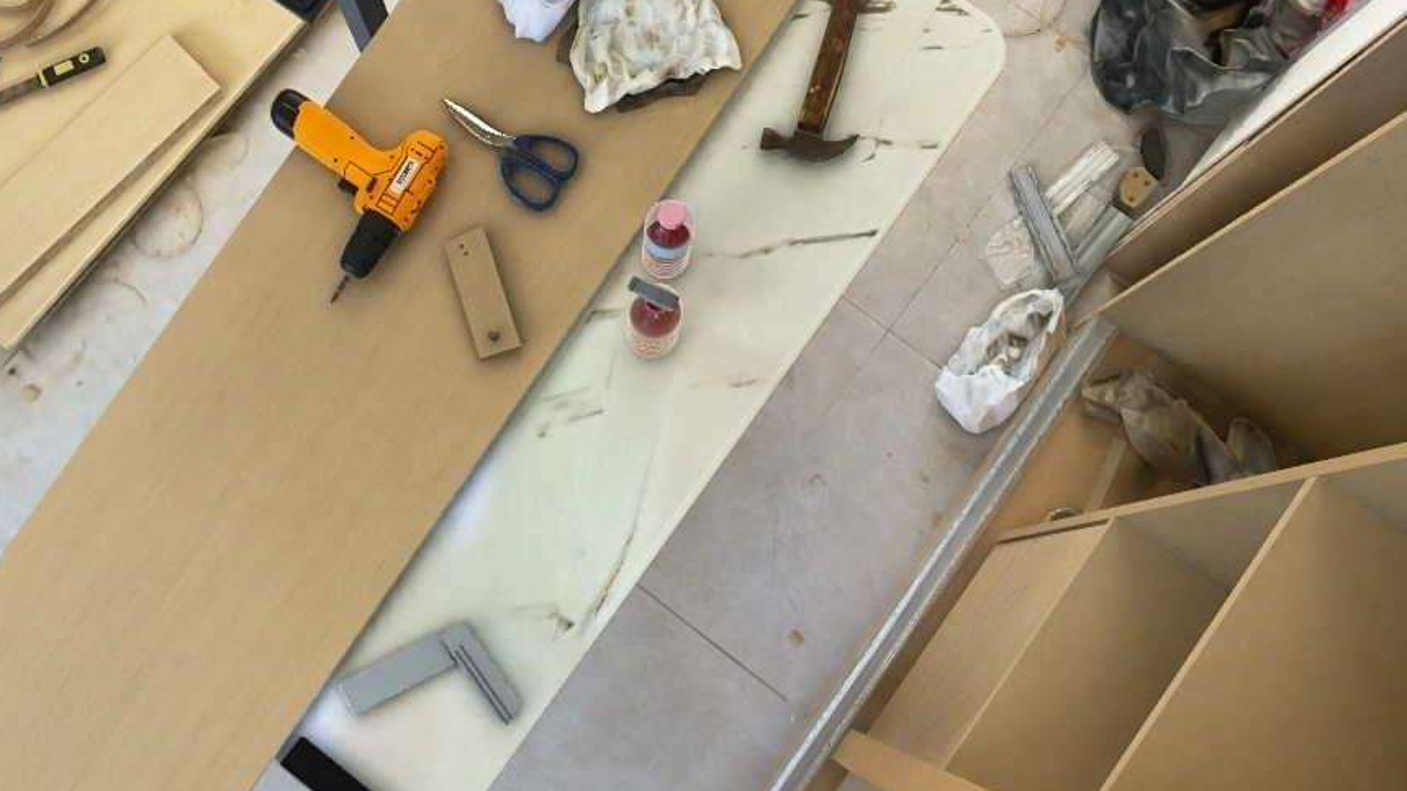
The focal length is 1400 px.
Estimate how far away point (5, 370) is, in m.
2.413
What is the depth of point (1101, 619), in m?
1.681
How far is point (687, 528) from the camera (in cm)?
234.7
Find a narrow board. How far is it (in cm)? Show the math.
Location: (179, 84)
Edges: (52, 142), (106, 200)
Size in pixels = sqrt((106 - 52)**2 + (200 - 142)**2) = 79 px
True size ~ 13.8 cm
Depth = focal length * true size / size in pixels = 1400 * 13.8 / 79 = 244.6 cm
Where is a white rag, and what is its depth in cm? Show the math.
Location: (659, 13)
Edges: (570, 53), (718, 9)
Size in pixels = sqrt((718 - 570)**2 + (53 - 9)**2) = 154 px
True size ~ 18.4 cm
Depth = focal length * true size / size in pixels = 1400 * 18.4 / 154 = 167.3 cm
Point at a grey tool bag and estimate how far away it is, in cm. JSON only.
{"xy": [1157, 46], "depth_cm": 228.9}
